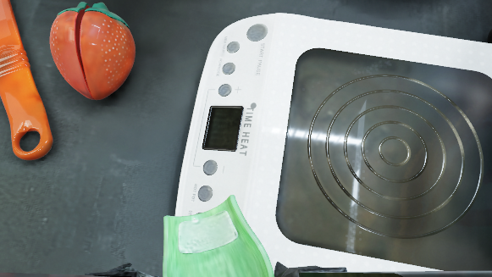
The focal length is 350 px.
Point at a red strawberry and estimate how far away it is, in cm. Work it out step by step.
Location: (105, 75)
Edges: (81, 54), (134, 44)
Apparent size = sqrt((134 - 81)^2 + (54 - 44)^2) = 54 px
Actual size: about 3.3 cm
Depth = focal length * actual size / apparent size = 350 * 3.3 / 54 = 21.4 cm
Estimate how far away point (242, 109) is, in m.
0.195
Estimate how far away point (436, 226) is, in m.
0.173
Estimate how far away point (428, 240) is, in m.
0.171
